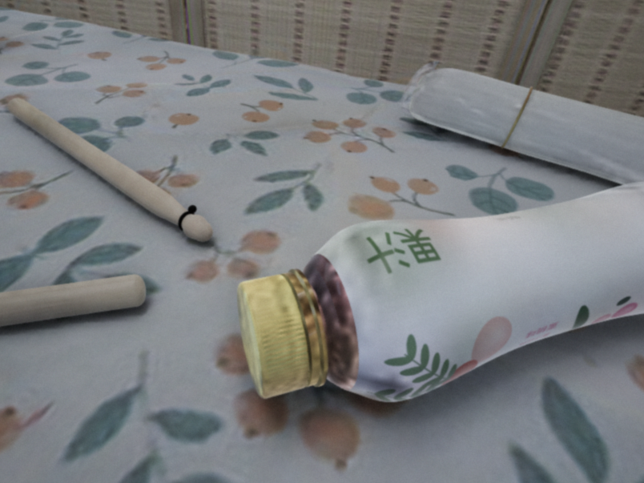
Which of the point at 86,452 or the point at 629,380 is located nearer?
the point at 86,452

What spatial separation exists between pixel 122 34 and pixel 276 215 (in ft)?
1.41

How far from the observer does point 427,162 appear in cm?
34.2

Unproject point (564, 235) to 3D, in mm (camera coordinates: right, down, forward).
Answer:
(99, -2, 177)

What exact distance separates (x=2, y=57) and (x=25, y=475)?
1.561 ft

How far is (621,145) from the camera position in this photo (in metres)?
0.32

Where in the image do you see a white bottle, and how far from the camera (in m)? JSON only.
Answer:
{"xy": [642, 245], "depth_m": 0.184}

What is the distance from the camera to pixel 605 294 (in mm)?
178

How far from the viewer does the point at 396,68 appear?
0.63 m

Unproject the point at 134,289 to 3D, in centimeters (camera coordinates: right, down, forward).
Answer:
(-8.7, 2.2, 19.2)

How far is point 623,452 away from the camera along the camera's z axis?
0.559 ft

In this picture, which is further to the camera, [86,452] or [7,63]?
[7,63]

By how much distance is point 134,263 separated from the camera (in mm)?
225

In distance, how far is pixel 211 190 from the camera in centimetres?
28.3

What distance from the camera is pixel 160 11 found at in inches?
25.10

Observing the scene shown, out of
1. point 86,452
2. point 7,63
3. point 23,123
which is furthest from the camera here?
point 7,63

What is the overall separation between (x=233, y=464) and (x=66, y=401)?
72mm

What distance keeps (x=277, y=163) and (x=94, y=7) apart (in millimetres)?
561
